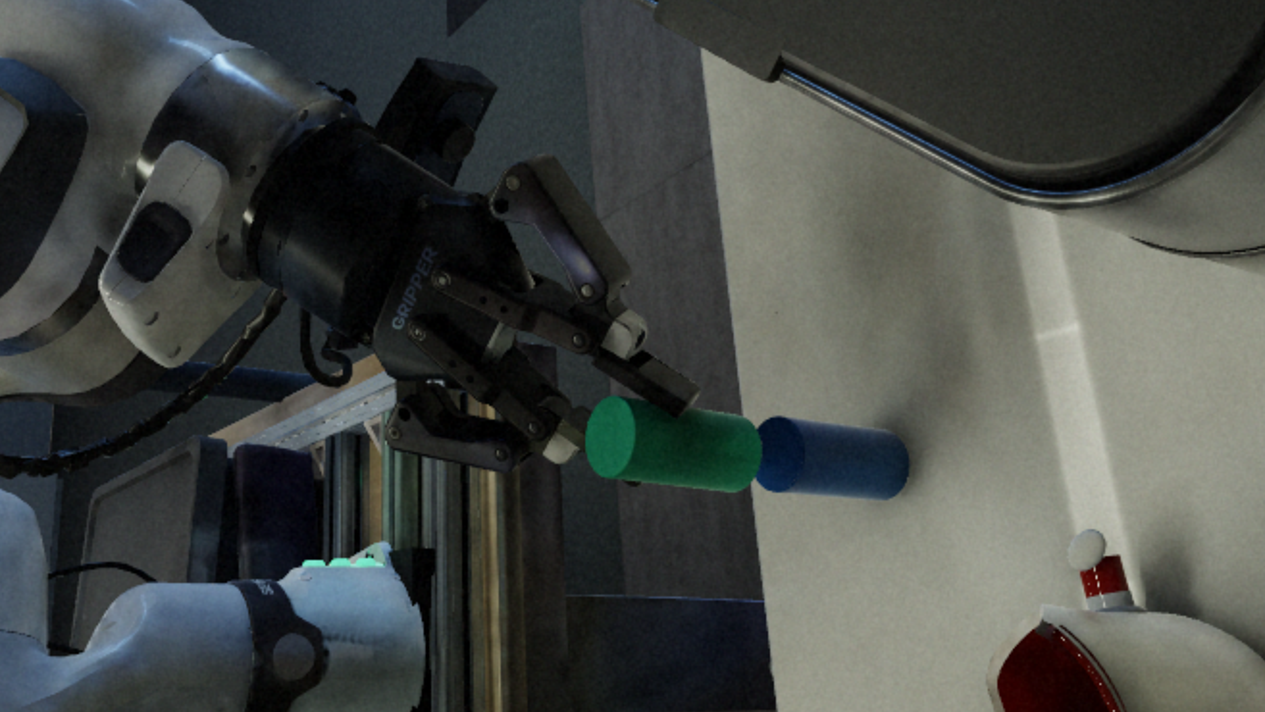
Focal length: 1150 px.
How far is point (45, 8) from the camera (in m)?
0.473
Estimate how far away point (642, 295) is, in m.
2.010
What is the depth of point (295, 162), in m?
0.440
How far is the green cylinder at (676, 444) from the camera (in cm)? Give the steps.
True size ≈ 6.7 cm
Edge pixels: (585, 434), (762, 454)
Size in pixels = √((762 − 585)² + (454 − 434)²) = 178 px
Depth = focal length × true size / size in pixels = 1150 × 6.7 / 178 = 43.3 cm
